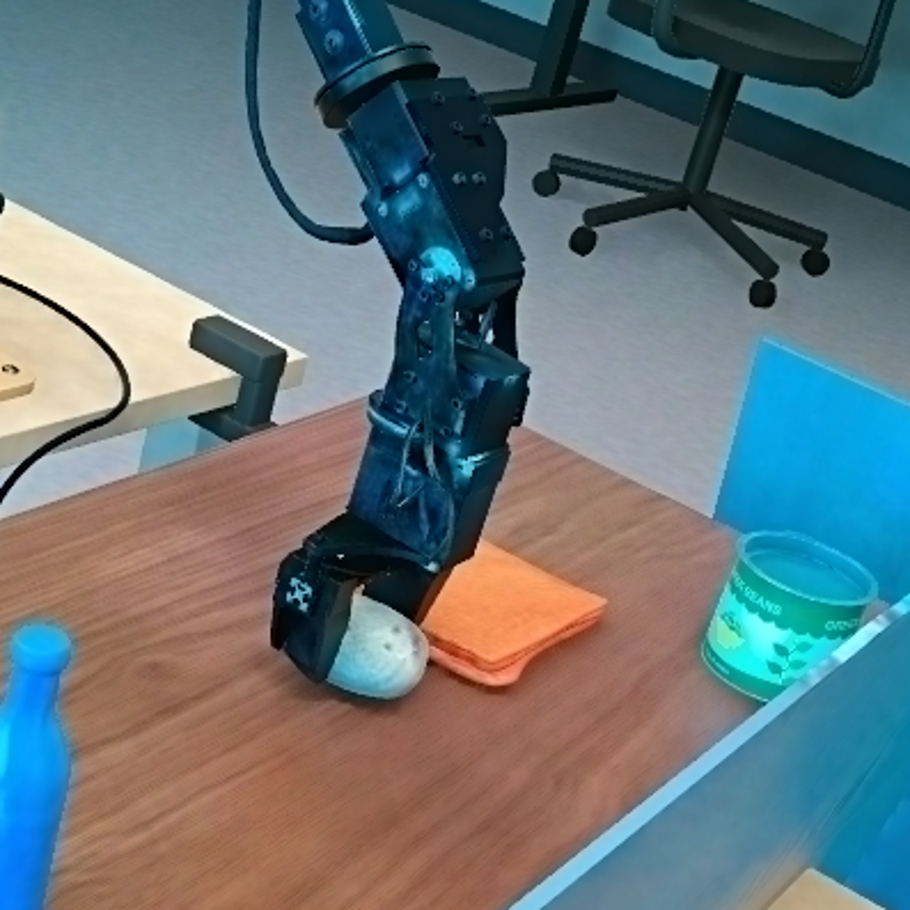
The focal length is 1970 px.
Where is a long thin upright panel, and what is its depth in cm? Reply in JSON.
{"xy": [778, 819], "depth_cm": 66.4}
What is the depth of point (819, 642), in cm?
86.3
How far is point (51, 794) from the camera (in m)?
0.582
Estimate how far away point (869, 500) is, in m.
1.122
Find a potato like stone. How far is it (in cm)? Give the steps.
Pixel: (377, 656)
Opposite edges: (368, 694), (395, 612)
Span in the image = √((395 - 368)² + (694 - 612)²) = 86 px
Actual span ≈ 3.5 cm
Distance from the camera = focal length · actual span / span in the image = 1970 · 3.5 / 86 = 80.2 cm
